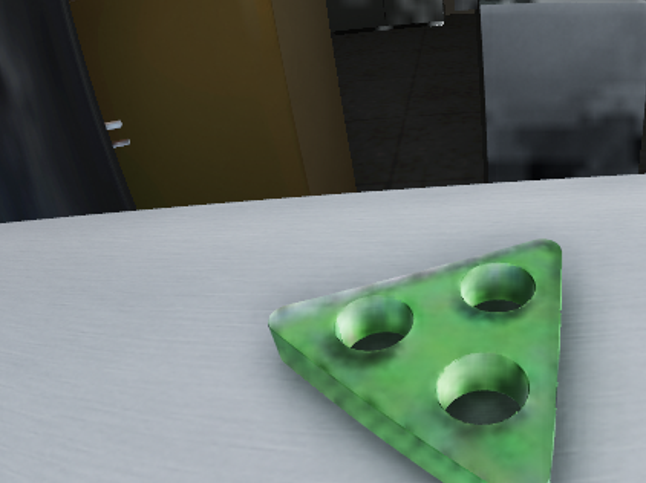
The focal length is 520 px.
Depth to the green triangle block at [366, 387], please. (in cm) Tell me briefly.
=> Depth: 7.2 centimetres.
What is the depth value of the point at [593, 243], in cm? Answer in a sentence.
=> I'd say 10.0 centimetres.
What is the distance between the camera and the point at [596, 242], in cm? Tell me briefly.
=> Looks like 10.0 centimetres.
Please report the distance between the lens and the point at [620, 359]. (in cm) Tell me briefly.
=> Somewhere near 7.4 centimetres.
Report the depth value at the point at [597, 372]. (in cm) Tell me briefly.
=> Maybe 7.4 centimetres.
What depth would a depth sensor at the camera report for the point at [634, 349], in cm? Answer in a sentence.
=> That's 7.5 centimetres.
Estimate the distance between the camera and the point at [94, 476]. (in cm) Answer in a sentence.
=> The point at [94, 476] sits about 7.7 centimetres away.
depth from camera for the point at [608, 236]
(in cm) Answer in a sentence.
=> It's 10.1 centimetres away.
